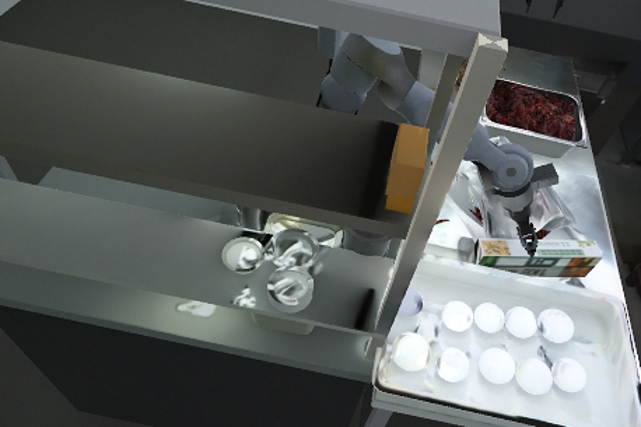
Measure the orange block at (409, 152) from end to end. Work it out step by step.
True size ≈ 10.6 cm
Endpoints: (401, 197), (415, 126)
Size in the image = √((415 − 401)² + (197 − 126)²) = 72 px
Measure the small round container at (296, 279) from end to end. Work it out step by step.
True size ≈ 9.4 cm
Endpoints: (290, 266), (290, 313)
Size in the image = 313 − 266 = 47 px
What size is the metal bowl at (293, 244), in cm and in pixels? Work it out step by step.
True size ≈ 10.7 cm
Endpoints: (267, 246), (319, 249)
Size in the image = √((319 − 267)² + (249 − 246)²) = 52 px
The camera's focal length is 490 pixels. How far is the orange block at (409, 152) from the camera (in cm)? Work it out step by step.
Depth = focal length × true size / size in the image = 490 × 10.6 / 72 = 72.1 cm
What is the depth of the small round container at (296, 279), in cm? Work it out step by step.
Depth = focal length × true size / size in the image = 490 × 9.4 / 47 = 98.0 cm
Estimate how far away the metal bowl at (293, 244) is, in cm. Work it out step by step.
Depth = focal length × true size / size in the image = 490 × 10.7 / 52 = 100.8 cm
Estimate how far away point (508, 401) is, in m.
1.05
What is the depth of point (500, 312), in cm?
113.0
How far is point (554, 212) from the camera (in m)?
1.26
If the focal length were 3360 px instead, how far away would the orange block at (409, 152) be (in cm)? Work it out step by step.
Depth = focal length × true size / size in the image = 3360 × 10.6 / 72 = 494.7 cm
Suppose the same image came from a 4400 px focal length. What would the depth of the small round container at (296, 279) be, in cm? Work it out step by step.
Depth = focal length × true size / size in the image = 4400 × 9.4 / 47 = 880.0 cm
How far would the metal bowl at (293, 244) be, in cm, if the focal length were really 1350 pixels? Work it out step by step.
Depth = focal length × true size / size in the image = 1350 × 10.7 / 52 = 277.8 cm
